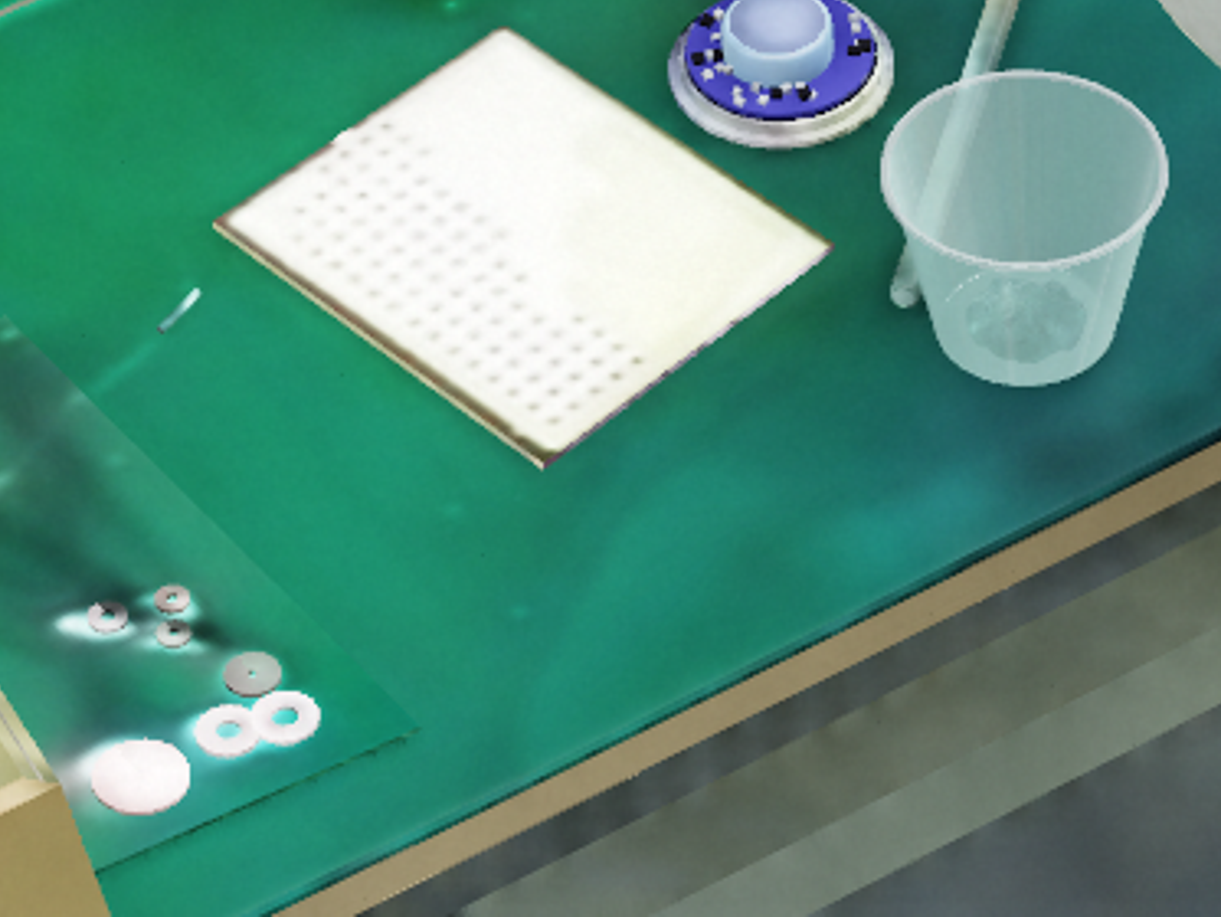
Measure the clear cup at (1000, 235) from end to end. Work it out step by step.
Actual size ≈ 8.2 cm
Edges: (955, 360), (1060, 74)
Size in pixels = √((1060 - 955)² + (360 - 74)²) = 305 px
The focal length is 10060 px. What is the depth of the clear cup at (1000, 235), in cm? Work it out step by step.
Distance from the camera = focal length × actual size / size in pixels = 10060 × 8.2 / 305 = 270.5 cm
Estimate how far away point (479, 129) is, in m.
2.783
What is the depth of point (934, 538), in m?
2.668
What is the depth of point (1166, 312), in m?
2.730
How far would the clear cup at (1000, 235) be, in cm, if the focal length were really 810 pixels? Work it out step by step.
Distance from the camera = focal length × actual size / size in pixels = 810 × 8.2 / 305 = 21.8 cm
